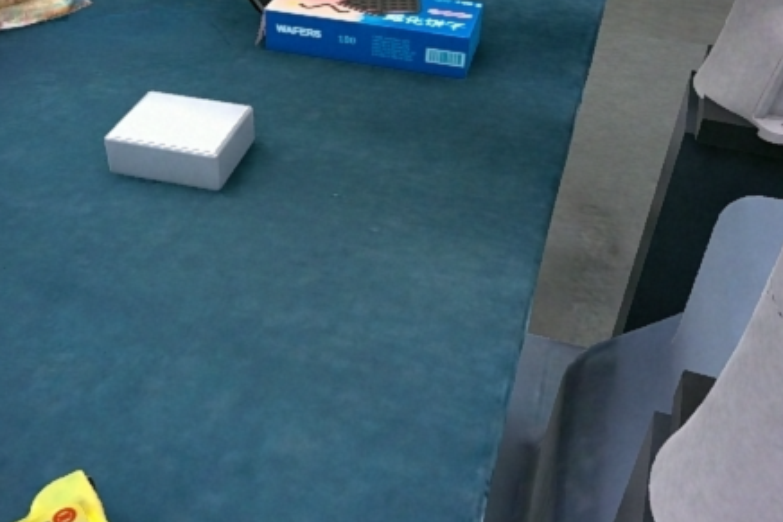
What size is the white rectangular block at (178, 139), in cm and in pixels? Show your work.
Physical size: about 11.0 cm
Edge pixels: (111, 129), (247, 150)
Size in pixels = sqrt((247 - 111)^2 + (150 - 129)^2) = 138 px
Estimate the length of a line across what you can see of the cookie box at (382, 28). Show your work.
Physical size: about 22.2 cm
Edge pixels: (262, 12), (479, 41)
Size in pixels = sqrt((479 - 262)^2 + (41 - 12)^2) = 219 px
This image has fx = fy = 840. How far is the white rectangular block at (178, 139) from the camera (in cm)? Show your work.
Depth = focal length * physical size / size in pixels = 840 * 11.0 / 138 = 67.0 cm
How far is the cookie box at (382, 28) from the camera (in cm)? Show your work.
Depth = focal length * physical size / size in pixels = 840 * 22.2 / 219 = 85.2 cm
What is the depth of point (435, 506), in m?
0.44
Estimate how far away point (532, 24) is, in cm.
95.8
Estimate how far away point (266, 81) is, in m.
0.82
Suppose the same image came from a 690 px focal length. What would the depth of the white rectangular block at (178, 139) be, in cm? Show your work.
Depth = focal length * physical size / size in pixels = 690 * 11.0 / 138 = 55.0 cm
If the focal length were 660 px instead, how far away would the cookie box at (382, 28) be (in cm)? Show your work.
Depth = focal length * physical size / size in pixels = 660 * 22.2 / 219 = 66.9 cm
